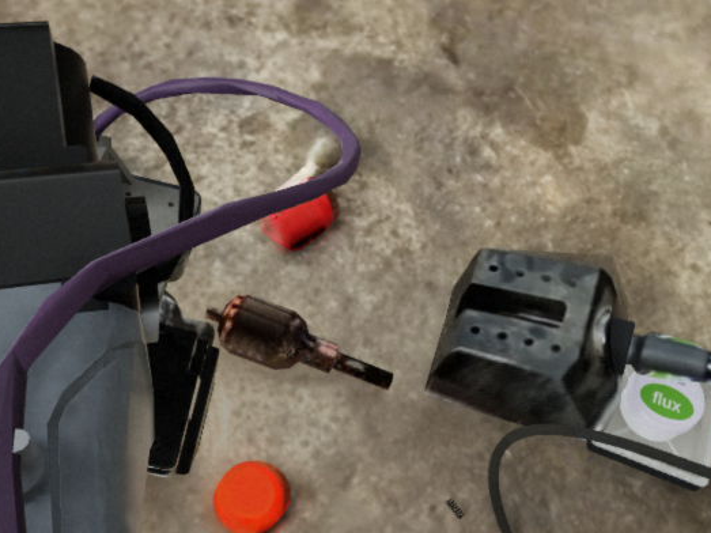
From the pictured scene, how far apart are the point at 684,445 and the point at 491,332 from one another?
0.147m

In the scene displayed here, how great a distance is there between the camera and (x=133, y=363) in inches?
9.11

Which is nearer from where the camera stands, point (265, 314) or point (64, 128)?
point (64, 128)

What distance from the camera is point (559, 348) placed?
519 millimetres

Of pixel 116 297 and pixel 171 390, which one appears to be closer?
pixel 116 297

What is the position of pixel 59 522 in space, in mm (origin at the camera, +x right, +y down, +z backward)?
(-57, 49, -193)

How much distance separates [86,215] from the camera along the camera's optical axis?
257 millimetres

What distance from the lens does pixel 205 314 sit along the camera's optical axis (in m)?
0.560

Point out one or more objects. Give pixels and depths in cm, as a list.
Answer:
- dark grey cable [499,448]: 49.9 cm
- orange bottle cap [263,495]: 51.5 cm
- motor armature [275,336]: 54.6 cm
- soldering iron [655,356]: 52.5 cm

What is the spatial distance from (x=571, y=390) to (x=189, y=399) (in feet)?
0.720

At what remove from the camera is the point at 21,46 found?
33.1 cm

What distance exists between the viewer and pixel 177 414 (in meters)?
0.428

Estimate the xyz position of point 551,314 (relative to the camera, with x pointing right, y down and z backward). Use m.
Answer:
(0.104, 0.026, -0.531)

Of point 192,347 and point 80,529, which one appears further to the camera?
point 192,347

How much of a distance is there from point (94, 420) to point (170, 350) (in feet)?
0.732

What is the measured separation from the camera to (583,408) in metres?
0.550

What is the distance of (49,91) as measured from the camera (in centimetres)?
32.8

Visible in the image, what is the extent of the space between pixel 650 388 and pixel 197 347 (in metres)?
0.265
